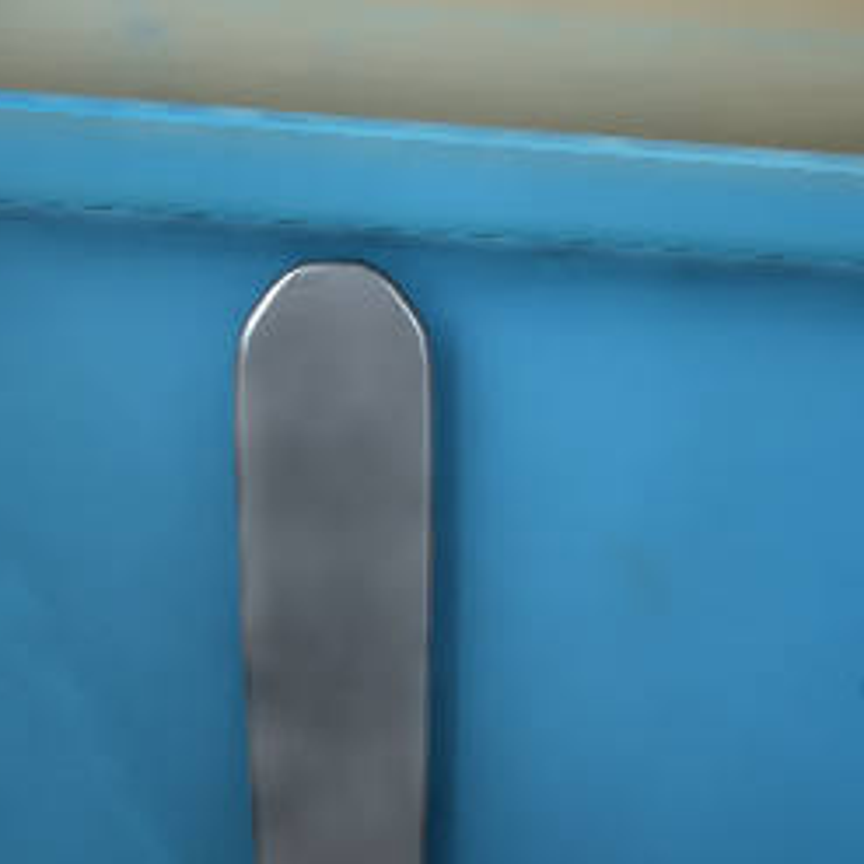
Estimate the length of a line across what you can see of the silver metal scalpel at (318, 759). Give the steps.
Real span: about 1.1 cm
Endpoints: (249, 759), (430, 759)
Span in pixels = 430 - 249 = 181 px
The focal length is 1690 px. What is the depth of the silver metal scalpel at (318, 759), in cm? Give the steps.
Distance from the camera = focal length * real span / span in pixels = 1690 * 1.1 / 181 = 10.3 cm
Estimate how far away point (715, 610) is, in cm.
9.8
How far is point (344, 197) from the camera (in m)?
0.09
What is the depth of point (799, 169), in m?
0.09
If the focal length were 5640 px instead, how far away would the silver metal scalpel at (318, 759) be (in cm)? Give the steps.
Distance from the camera = focal length * real span / span in pixels = 5640 * 1.1 / 181 = 34.3 cm
